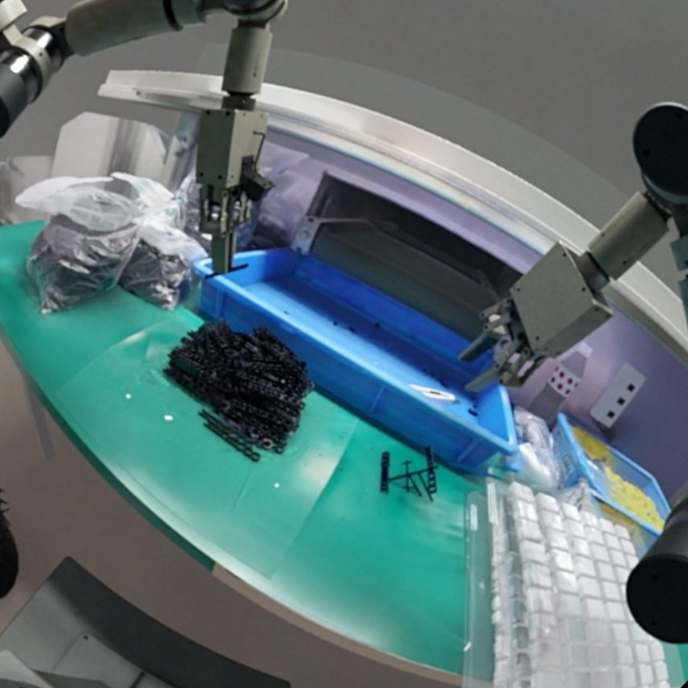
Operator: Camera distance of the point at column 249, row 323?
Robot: 49.1 centimetres
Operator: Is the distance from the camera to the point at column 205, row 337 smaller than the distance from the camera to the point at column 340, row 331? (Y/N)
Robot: Y
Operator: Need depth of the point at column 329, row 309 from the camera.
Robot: 71.5 centimetres
